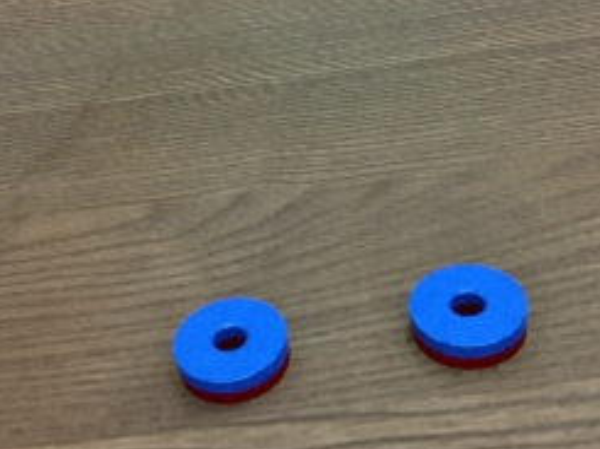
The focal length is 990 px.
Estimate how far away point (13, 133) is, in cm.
48.3
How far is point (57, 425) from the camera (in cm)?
32.4
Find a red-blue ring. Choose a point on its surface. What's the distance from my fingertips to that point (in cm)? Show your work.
Where the fingertips would meet: at (388, 365), depth ≈ 9.7 cm
Red-blue ring: at (432, 322), depth ≈ 32.1 cm
Forward = object depth − fingertip depth = 32.1 − 9.7 = 22.4 cm
Right of the fingertips ≈ 4.1 cm
Down from the fingertips ≈ 3.8 cm
Distance = √(forward² + right² + down²) = √(22.4² + 4.1² + 3.8²) = 23.1 cm
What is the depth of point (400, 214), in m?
0.388
